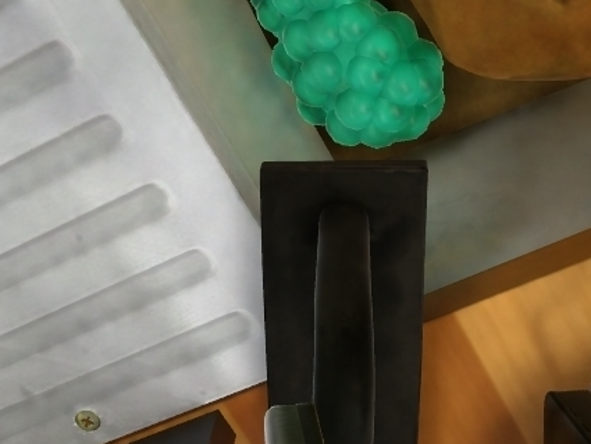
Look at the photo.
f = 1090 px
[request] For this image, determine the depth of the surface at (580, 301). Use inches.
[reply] 9.4 inches
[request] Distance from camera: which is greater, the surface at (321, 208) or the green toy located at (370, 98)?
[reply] the green toy located at (370, 98)
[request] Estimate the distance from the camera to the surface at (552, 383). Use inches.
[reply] 9.9 inches
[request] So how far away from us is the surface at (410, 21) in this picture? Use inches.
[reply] 11.6 inches
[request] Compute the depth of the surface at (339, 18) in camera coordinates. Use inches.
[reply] 11.3 inches
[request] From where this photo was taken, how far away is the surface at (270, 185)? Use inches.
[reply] 8.8 inches
